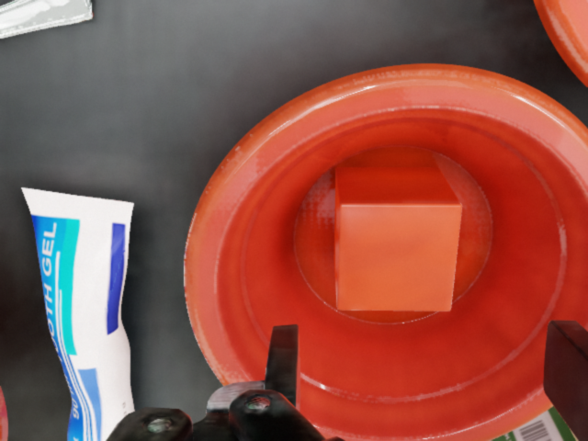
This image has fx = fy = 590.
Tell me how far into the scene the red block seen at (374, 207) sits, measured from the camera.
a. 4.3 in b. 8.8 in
b. 8.8 in
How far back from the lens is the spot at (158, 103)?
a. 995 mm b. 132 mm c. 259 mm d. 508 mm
c. 259 mm
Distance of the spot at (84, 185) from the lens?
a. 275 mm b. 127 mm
a. 275 mm
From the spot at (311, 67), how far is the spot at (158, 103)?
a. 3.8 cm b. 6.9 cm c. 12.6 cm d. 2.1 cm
b. 6.9 cm
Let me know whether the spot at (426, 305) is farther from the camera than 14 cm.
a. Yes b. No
a. Yes
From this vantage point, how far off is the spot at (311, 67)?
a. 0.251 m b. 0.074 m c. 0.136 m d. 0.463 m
a. 0.251 m
